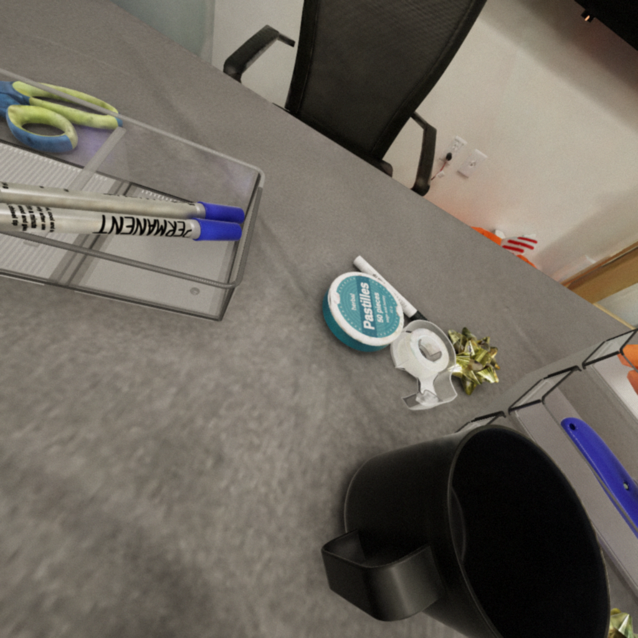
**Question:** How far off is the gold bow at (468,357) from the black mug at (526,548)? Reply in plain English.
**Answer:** Straight-line distance, the black mug at (526,548) to the gold bow at (468,357): 15.1 cm.

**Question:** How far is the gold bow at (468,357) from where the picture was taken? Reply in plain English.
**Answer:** From the lens, the gold bow at (468,357) is about 27.3 cm away.

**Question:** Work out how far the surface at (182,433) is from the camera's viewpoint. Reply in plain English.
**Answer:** Along the camera's viewing axis, the surface at (182,433) is 18.1 cm out.

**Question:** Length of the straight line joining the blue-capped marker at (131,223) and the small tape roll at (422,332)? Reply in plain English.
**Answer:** The straight-line distance between the blue-capped marker at (131,223) and the small tape roll at (422,332) is 24.6 cm.

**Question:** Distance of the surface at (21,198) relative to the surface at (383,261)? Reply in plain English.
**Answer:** Measured in 3D, the distance from the surface at (383,261) to the surface at (21,198) is 29.7 cm.

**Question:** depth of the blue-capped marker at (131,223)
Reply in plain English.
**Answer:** Seen from the camera, the blue-capped marker at (131,223) lies at a depth of 18.4 cm.

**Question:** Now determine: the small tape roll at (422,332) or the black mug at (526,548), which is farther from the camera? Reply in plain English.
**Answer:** From the camera's viewpoint, the farther of the small tape roll at (422,332) and the black mug at (526,548) is the small tape roll.

